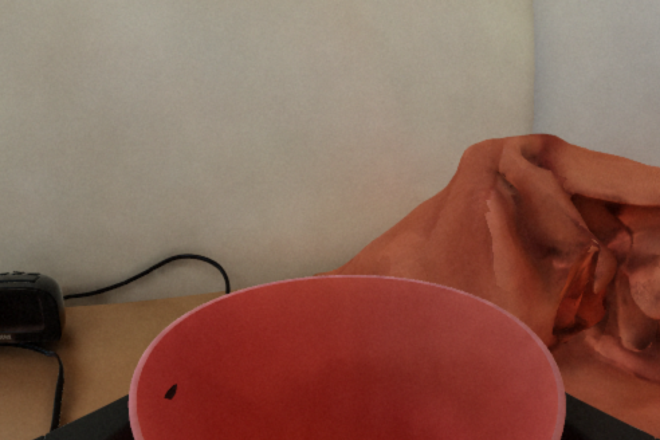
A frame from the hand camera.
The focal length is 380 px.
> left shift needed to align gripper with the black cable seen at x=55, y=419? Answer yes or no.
Yes.
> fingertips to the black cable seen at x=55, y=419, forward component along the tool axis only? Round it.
Estimated 4 centimetres.
